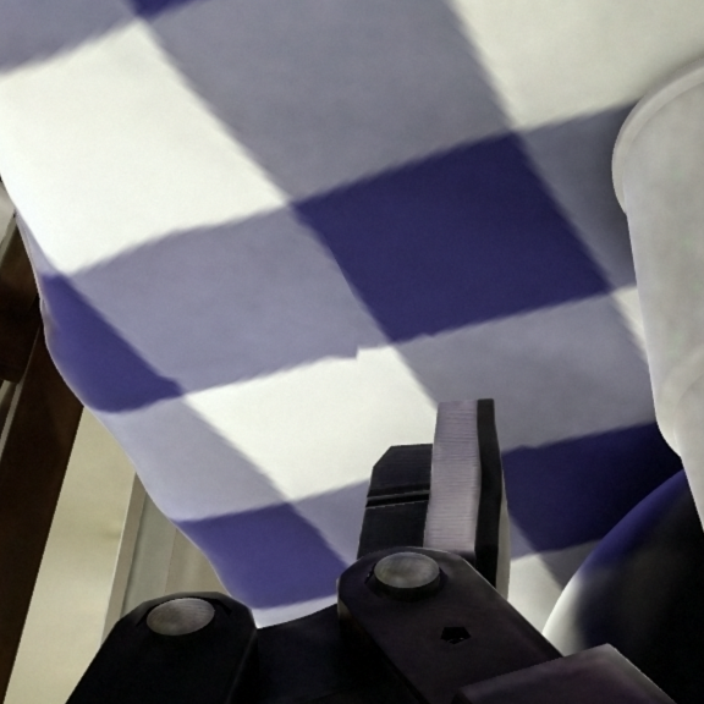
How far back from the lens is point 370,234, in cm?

Around 24 cm.

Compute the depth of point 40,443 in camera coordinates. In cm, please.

I'd say 67 cm.

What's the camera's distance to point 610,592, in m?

0.26 m or so.

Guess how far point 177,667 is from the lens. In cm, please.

I'd say 11 cm.

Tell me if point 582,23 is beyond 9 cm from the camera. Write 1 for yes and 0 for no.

1

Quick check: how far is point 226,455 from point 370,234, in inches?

I'd say 3 in.

